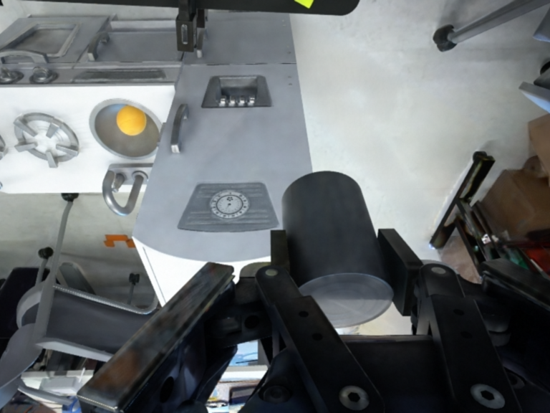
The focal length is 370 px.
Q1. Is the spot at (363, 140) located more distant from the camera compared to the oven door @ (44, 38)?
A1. yes

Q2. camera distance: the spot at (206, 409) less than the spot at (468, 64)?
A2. yes

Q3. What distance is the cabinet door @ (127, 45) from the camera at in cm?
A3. 88.1

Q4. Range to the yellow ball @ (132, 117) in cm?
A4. 80.9

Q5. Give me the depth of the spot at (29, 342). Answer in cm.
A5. 118.5

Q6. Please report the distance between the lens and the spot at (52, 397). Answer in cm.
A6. 151.0

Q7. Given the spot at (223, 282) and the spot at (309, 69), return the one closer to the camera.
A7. spot at (223, 282)

